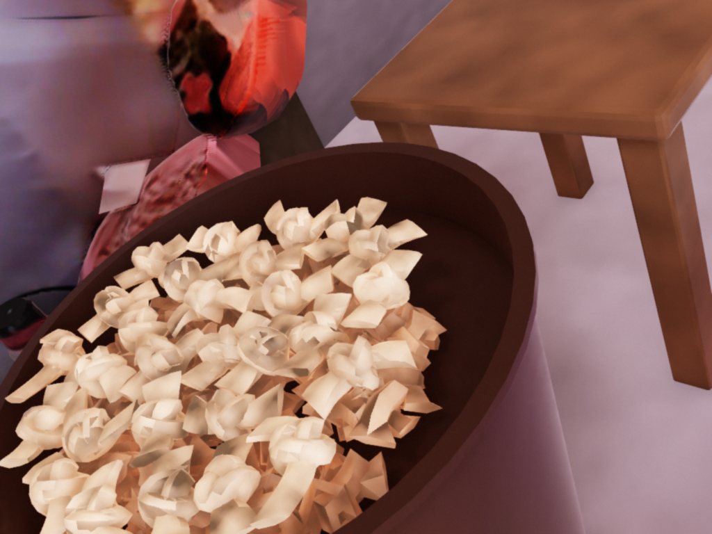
Q: camera distance: the pale knot at pixel 352,222 less than the point at 568,117? (Y/N)
A: Y
Q: Between the point at 355,233 and the point at 17,341, which is nearer the lens?
A: the point at 355,233
Q: What's the distance from my viewpoint to the point at 369,158?
A: 55 centimeters
Q: Calculate the distance from the point at 369,158 to the pale knot at pixel 352,222.
A: 10 centimeters
Q: What is the distance between the camera and the point at 600,54?
A: 61 centimeters
